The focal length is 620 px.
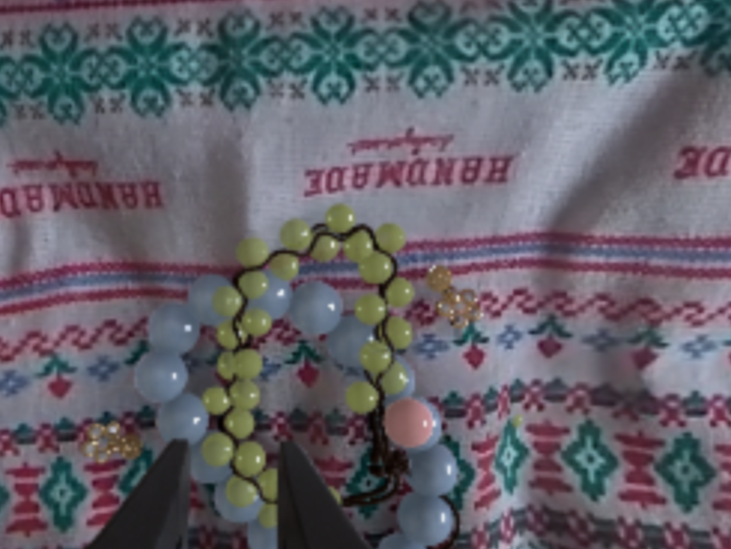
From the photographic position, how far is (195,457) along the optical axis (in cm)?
13.2

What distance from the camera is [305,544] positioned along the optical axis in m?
0.072

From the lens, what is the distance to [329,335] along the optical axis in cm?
13.3

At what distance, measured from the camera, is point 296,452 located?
0.325 ft

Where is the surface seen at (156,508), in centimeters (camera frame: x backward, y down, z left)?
(-7.6, 3.0, 2.7)

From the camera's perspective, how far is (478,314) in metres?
0.141

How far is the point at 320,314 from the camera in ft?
0.418

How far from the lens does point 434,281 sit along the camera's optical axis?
13.5cm

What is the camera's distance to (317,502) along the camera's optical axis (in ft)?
0.271

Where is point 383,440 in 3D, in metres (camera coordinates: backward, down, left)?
(-0.132, 0.034, -0.002)

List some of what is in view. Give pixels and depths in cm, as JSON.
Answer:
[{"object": "small gold stud earring", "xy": [440, 281], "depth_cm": 13.4}, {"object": "light green bead bracelet", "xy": [320, 243], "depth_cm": 12.9}, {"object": "light blue bead bracelet", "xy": [165, 389], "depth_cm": 12.6}]
